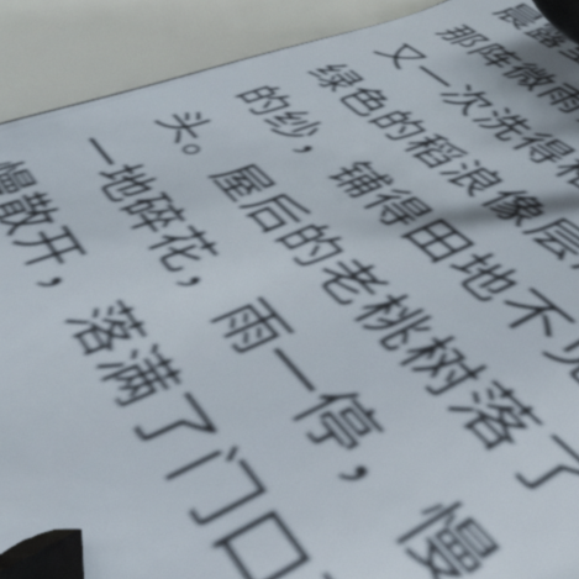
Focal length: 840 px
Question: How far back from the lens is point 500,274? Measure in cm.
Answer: 19.3 cm

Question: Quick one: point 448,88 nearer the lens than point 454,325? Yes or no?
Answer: no

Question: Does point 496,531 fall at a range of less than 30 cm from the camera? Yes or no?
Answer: yes

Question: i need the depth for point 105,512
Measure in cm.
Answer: 14.7 cm

